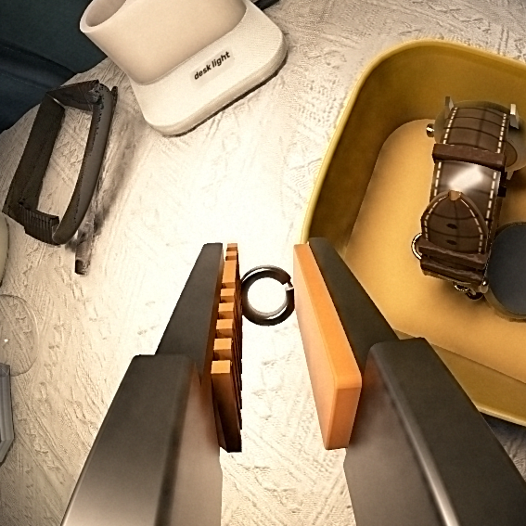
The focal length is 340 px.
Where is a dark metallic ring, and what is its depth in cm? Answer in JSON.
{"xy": [282, 310], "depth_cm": 7.1}
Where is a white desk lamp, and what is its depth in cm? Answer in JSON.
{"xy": [231, 49], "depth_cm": 17.8}
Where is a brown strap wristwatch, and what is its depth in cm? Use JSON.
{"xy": [459, 225], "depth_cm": 7.2}
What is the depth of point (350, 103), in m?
0.10
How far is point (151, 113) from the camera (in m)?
0.19
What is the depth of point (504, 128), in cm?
7.5
